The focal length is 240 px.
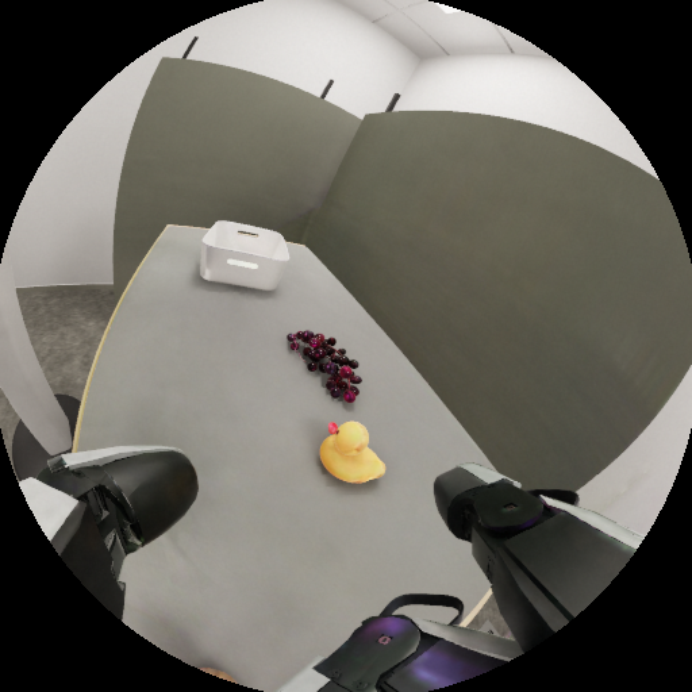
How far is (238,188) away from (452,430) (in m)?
1.386

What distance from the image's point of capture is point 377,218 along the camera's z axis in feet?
2.893

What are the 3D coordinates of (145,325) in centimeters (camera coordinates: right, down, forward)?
(-33.6, -3.5, 31.2)

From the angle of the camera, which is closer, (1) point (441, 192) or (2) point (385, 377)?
(2) point (385, 377)

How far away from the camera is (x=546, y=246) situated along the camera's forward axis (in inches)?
16.59

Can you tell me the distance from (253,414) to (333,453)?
4.52 inches

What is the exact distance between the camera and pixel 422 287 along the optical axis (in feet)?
2.422

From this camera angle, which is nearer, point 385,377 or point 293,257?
point 385,377

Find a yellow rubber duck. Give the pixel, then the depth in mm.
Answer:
(345, 443), 247 mm

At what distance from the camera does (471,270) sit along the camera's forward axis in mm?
602

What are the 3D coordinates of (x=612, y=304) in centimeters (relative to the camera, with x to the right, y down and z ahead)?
(58.7, -9.1, 30.0)

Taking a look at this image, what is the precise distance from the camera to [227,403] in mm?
288

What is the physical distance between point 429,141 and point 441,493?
1.032 metres

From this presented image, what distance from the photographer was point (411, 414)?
1.390ft

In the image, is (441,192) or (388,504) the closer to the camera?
(388,504)

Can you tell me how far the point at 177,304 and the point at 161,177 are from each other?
1.009m

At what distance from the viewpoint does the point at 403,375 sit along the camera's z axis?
0.519 m

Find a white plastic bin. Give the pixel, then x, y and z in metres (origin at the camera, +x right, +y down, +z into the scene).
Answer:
[265, 253], at (-0.265, -0.306, 0.740)

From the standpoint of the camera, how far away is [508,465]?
49.9cm
